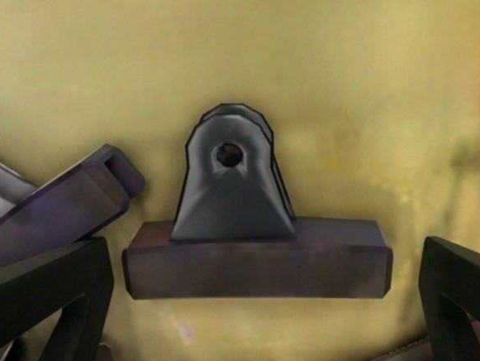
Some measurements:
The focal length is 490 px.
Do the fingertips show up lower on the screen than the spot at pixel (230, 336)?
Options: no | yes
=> no
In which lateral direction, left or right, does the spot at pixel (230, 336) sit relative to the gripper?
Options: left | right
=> left
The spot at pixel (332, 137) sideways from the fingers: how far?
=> Right 1.6 cm
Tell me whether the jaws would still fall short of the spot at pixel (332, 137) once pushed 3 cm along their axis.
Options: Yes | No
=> No
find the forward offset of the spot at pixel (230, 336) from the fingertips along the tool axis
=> 1.0 cm
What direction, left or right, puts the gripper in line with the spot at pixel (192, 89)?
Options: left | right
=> left
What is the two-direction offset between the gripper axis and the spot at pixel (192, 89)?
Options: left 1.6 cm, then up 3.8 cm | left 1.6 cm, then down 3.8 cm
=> left 1.6 cm, then up 3.8 cm
